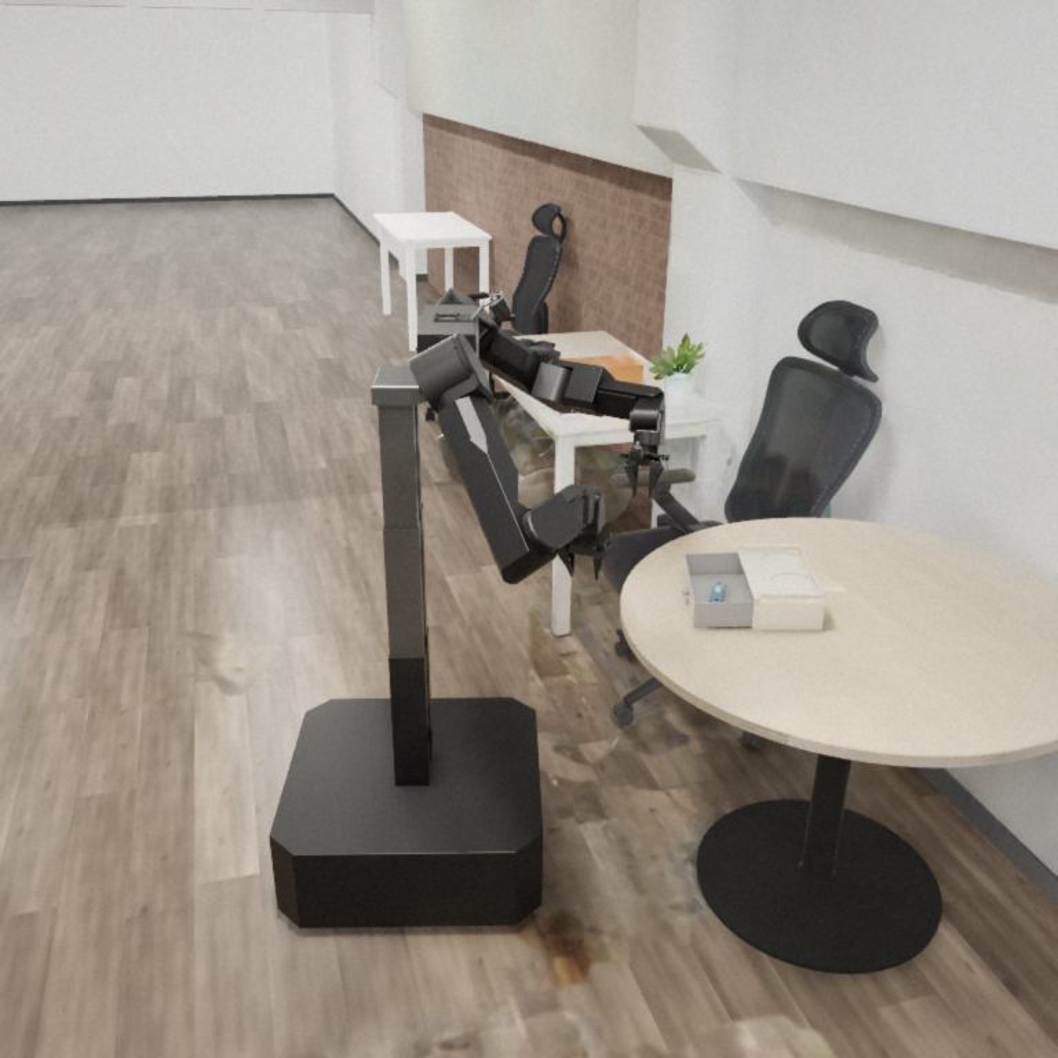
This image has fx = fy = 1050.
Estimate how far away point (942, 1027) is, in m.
2.162
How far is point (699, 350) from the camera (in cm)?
346.3
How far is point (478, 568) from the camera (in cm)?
407.5
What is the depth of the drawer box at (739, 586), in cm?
217.8
